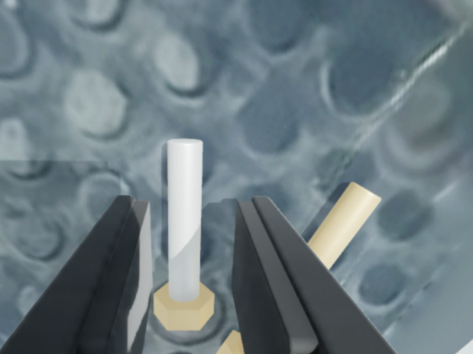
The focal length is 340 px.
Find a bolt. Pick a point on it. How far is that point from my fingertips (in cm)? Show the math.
Where the fingertips would meet: pixel (192, 246), depth ≈ 7.5 cm
Bolt: pixel (170, 305), depth ≈ 8.3 cm
Ahead = object depth - fingertip depth = 8.3 - 7.5 = 0.8 cm
Right of the fingertips ≈ -0.6 cm
Down from the fingertips ≈ 1.6 cm
Straight-line distance = sqrt(ahead^2 + right^2 + down^2) = sqrt(0.8^2 + (-0.6)^2 + 1.6^2) = 1.9 cm
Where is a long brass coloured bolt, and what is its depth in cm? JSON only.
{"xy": [354, 216], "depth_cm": 8.0}
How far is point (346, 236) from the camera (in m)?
0.081
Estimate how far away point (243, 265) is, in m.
0.063
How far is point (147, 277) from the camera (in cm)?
6.8
